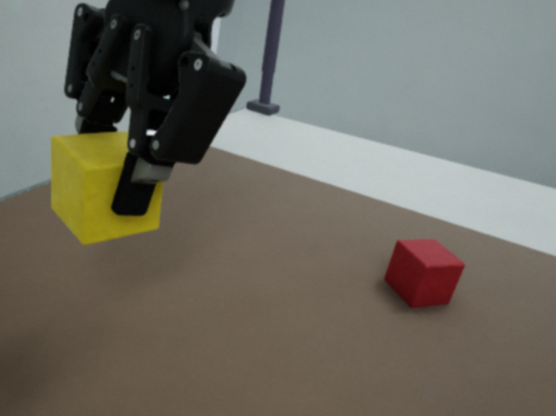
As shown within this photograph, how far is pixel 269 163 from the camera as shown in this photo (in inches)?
30.40

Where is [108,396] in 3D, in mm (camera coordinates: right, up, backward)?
(-110, -123, -312)

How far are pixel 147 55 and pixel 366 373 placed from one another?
28.1cm

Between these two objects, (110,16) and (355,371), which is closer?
(110,16)

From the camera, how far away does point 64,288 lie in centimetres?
40.0

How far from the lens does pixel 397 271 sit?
48.8 centimetres

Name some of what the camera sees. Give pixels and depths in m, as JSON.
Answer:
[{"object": "yellow block", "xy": [93, 175], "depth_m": 0.260}, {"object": "red block", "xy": [418, 273], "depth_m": 0.458}]

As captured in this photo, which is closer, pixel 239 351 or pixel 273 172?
pixel 239 351

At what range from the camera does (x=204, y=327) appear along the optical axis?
389 mm

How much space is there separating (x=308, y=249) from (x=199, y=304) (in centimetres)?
16.6

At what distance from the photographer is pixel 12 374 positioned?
312 millimetres

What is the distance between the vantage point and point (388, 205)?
2.305 feet

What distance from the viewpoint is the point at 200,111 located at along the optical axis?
9.41 inches

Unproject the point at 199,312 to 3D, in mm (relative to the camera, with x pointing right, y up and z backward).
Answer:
(-66, -88, -405)

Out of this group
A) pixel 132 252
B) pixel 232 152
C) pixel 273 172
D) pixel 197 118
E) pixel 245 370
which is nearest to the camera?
pixel 197 118

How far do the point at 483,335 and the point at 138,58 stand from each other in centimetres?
38.9

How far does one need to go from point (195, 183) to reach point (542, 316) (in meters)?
0.435

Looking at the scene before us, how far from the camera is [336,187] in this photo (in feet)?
2.385
